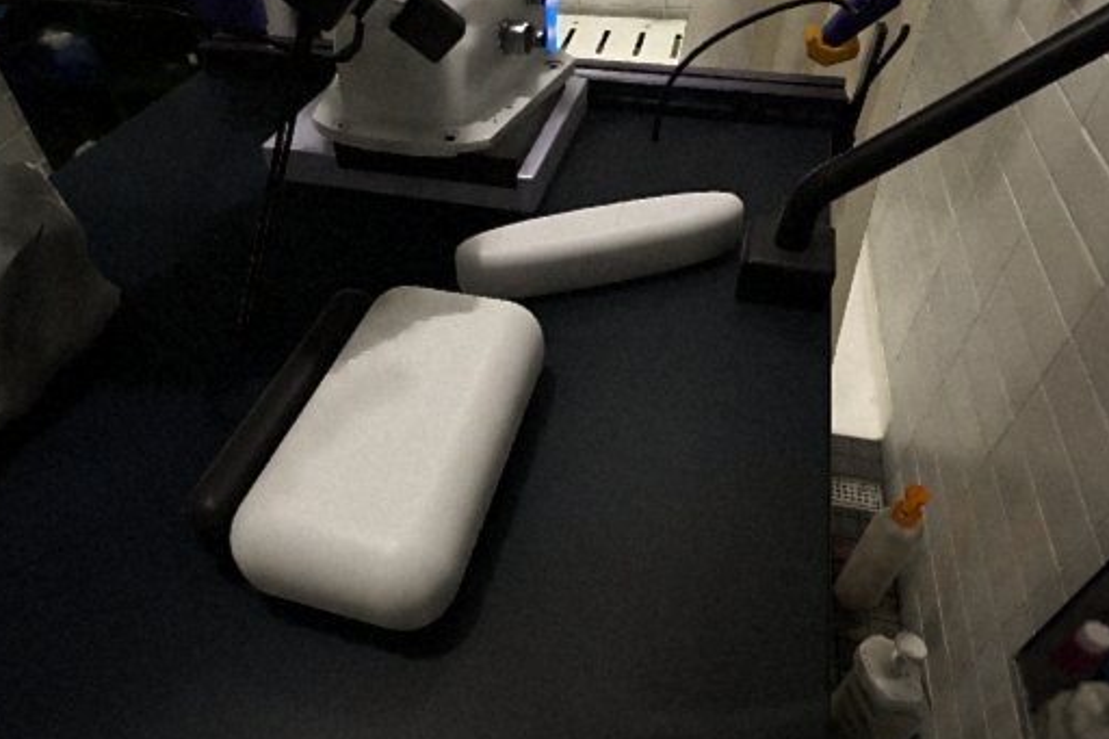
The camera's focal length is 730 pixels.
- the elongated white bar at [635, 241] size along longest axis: 176 mm
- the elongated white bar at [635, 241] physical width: 46 mm
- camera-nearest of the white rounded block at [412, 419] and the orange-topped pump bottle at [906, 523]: the white rounded block
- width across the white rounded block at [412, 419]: 115 mm
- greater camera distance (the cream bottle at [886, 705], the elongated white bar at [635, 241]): the cream bottle
